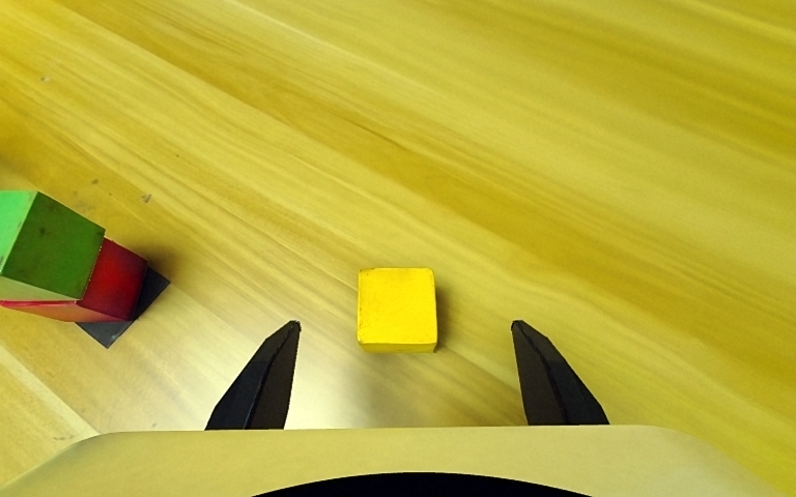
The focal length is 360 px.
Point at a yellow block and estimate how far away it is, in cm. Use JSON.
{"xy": [380, 320], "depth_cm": 17.2}
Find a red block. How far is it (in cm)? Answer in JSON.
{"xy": [117, 274], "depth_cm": 20.3}
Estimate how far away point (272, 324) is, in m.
0.212
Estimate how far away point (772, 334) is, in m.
0.207
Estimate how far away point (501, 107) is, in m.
0.276
